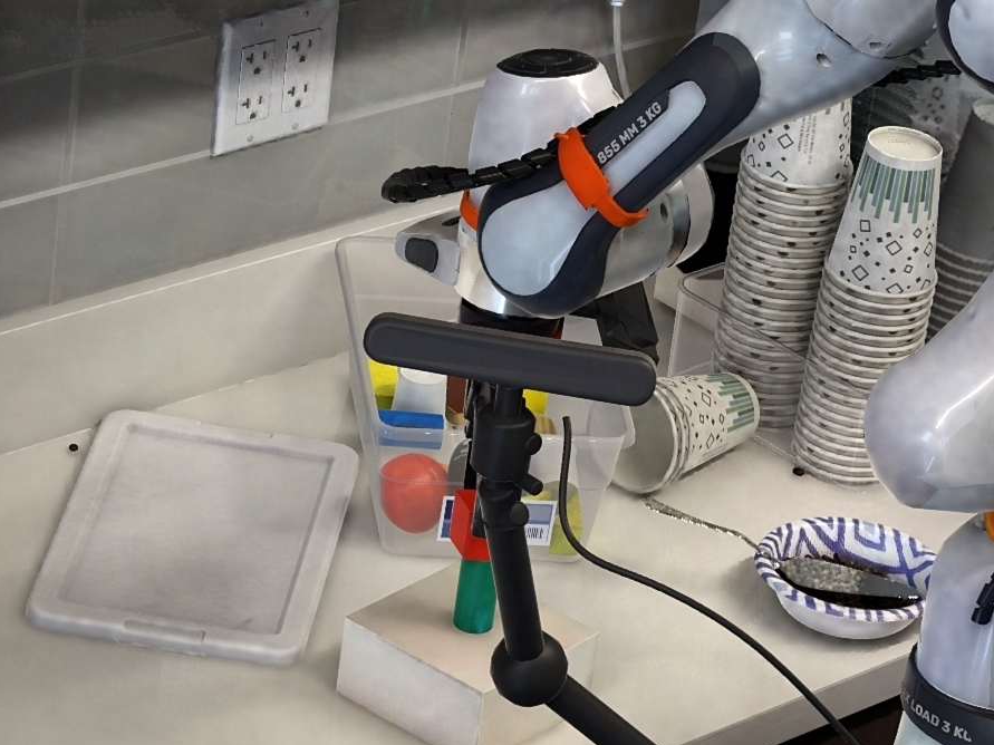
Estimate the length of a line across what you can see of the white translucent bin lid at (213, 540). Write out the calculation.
Physical size ≈ 20.5 cm
Edges: (62, 516), (331, 560)
Size in pixels = √((331 − 62)² + (560 − 516)²) = 273 px
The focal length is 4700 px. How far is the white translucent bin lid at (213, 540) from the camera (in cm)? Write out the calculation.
Depth = focal length × physical size ÷ size in pixels = 4700 × 20.5 ÷ 273 = 352.9 cm
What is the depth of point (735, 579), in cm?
361.7
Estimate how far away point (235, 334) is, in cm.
376.2
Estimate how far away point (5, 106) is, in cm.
350.6
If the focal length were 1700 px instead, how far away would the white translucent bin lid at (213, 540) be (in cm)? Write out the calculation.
Depth = focal length × physical size ÷ size in pixels = 1700 × 20.5 ÷ 273 = 127.7 cm
